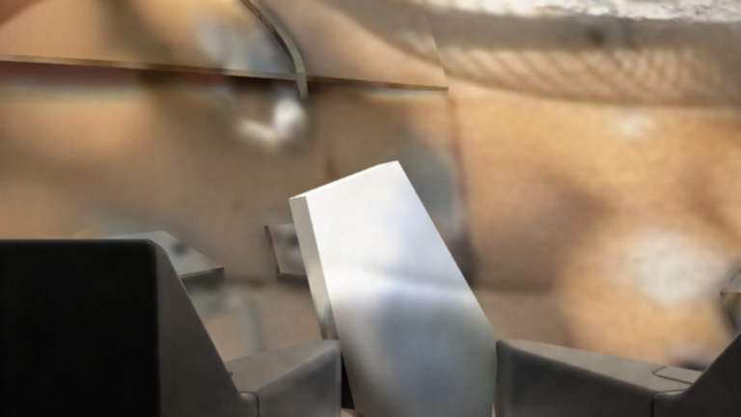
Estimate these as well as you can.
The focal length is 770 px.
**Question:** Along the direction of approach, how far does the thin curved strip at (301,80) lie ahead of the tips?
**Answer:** 18.3 cm

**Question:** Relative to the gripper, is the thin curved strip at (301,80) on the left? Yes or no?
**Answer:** yes

